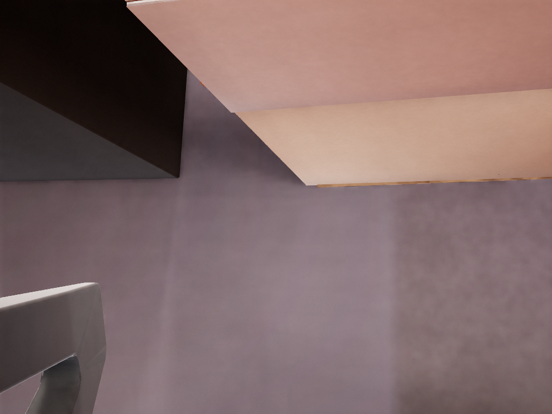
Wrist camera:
Prompt: Compute the depth of the spot at pixel (385, 143) in camera coordinates. No need to be exact. Write numbers in words.
Response: Ninety-four centimetres.

Prompt: depth of the spot at pixel (209, 325)
No need to be exact. Write numbers in words.
Response: One hundred twenty-five centimetres.

Prompt: What's the camera's distance to the spot at pixel (141, 334)? No need to be exact. Write numbers in words.
Response: One hundred twenty-eight centimetres.

Prompt: Depth to the spot at pixel (488, 278), please. No need to be exact. Write numbers in words.
Response: One hundred thirteen centimetres.

Prompt: Depth of the spot at pixel (160, 378) from the viewer? No need to be exact. Write numbers in words.
Response: One hundred twenty-six centimetres.

Prompt: how far away is the spot at pixel (238, 226) from the camera in this shot
No need to be exact. Write numbers in words.
Response: One hundred twenty-seven centimetres.

Prompt: Estimate depth: the spot at pixel (404, 279). No need to be exact. Write numbers in words.
Response: One hundred sixteen centimetres.

Prompt: How far is it from the spot at pixel (404, 279) over to the spot at pixel (209, 325)? No need to be exact. Write numbers in words.
Response: Thirty-eight centimetres.

